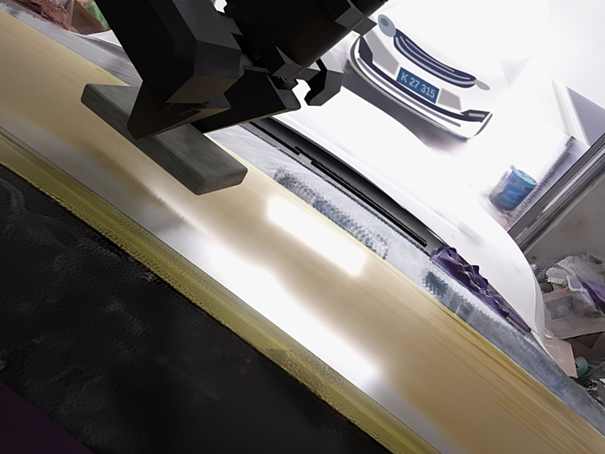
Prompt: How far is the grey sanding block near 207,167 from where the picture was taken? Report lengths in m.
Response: 0.281

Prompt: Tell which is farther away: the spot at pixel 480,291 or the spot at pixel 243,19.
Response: spot at pixel 480,291

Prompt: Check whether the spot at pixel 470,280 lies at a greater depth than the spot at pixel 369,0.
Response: Yes.

